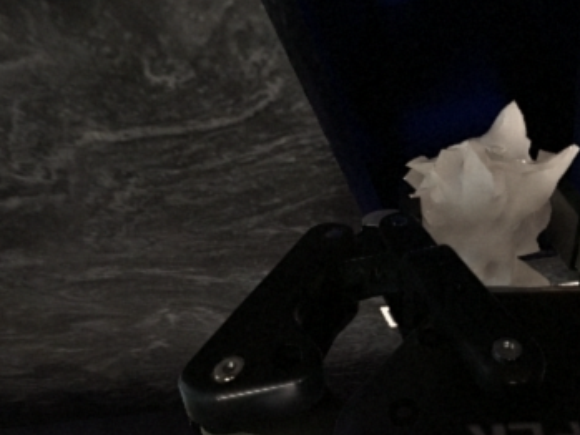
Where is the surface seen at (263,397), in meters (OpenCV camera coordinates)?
(-0.002, 0.029, 0.077)

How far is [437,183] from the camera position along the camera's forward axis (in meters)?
0.13

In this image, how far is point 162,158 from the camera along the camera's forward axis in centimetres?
24.0

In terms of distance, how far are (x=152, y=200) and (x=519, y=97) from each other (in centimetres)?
47.1

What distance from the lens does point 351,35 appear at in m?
0.70

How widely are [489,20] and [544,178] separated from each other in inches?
27.46

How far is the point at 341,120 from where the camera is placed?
0.764 feet

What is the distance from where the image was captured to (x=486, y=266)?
0.469ft

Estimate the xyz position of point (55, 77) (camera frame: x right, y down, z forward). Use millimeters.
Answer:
(-92, -63, 215)

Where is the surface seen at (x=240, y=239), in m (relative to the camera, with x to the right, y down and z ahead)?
(-0.022, 0.011, 0.283)

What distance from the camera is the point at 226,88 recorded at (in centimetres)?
19.7

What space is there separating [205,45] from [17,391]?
492mm

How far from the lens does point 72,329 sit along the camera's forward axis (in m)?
0.42

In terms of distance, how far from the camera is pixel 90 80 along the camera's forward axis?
0.694 feet

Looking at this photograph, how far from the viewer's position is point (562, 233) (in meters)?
0.12
